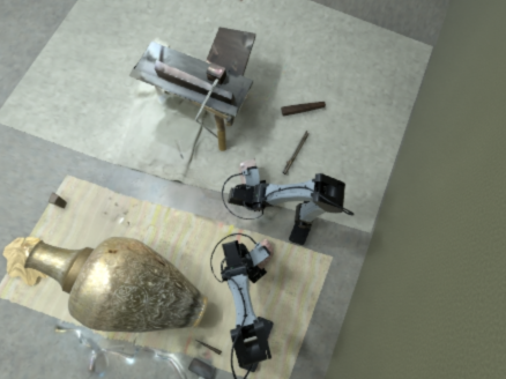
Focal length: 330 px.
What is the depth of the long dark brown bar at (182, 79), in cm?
116.3
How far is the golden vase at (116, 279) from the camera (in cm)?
107.1
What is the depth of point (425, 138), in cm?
123.3
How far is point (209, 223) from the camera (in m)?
1.377
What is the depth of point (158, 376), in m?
1.231
